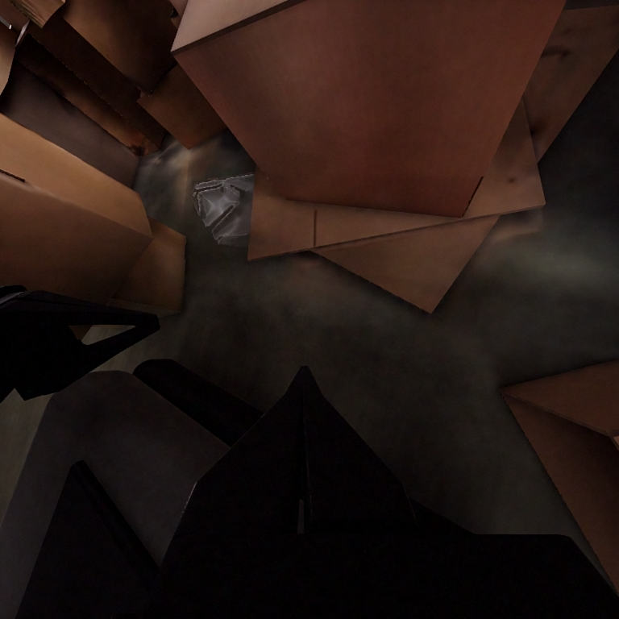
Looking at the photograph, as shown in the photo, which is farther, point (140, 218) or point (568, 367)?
point (140, 218)

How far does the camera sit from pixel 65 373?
0.494 feet

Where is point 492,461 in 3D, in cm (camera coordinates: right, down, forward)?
(18.8, 15.6, 21.1)

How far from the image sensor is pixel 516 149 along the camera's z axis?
22.4 centimetres

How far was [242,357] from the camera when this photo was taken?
36.5 cm

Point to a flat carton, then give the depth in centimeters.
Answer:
[405, 259], 25.5 centimeters

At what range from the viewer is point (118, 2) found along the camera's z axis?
325 mm

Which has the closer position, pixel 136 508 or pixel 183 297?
pixel 136 508

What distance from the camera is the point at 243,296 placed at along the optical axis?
39.1 centimetres

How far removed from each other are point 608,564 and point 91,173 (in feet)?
2.313

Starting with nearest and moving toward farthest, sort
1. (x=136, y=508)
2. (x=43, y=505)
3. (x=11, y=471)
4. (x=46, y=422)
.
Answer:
(x=136, y=508) → (x=43, y=505) → (x=46, y=422) → (x=11, y=471)

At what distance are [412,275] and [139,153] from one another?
95.1cm

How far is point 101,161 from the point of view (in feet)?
1.983

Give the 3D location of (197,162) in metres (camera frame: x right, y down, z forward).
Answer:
(-0.295, -0.389, 0.544)

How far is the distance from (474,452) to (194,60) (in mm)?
456

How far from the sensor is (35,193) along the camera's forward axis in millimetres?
217

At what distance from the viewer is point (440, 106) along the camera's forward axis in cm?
14.0

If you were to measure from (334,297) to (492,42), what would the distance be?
9.74 inches
